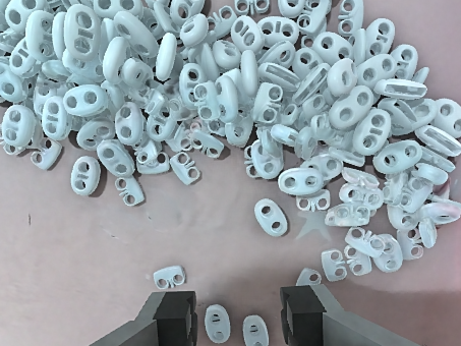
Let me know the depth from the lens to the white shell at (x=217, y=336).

14.1 centimeters.

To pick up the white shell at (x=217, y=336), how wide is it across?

1.4 centimeters.

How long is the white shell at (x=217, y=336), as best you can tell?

2.2 centimeters.

